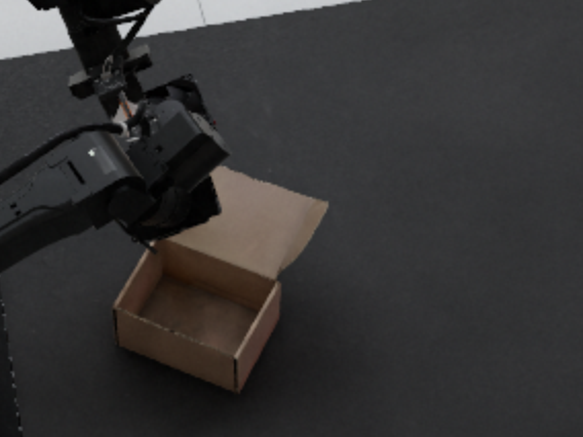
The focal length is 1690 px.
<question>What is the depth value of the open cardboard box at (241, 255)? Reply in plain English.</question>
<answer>Somewhere near 2.13 m.</answer>
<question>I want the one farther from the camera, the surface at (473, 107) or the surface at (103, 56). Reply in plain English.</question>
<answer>That's the surface at (473, 107).</answer>
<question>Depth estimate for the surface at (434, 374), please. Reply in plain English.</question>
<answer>2.14 m from the camera.</answer>
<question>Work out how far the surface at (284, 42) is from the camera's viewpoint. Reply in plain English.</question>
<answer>Somewhere near 2.47 m.</answer>
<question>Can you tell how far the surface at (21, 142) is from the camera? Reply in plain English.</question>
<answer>Depth: 2.35 m.</answer>
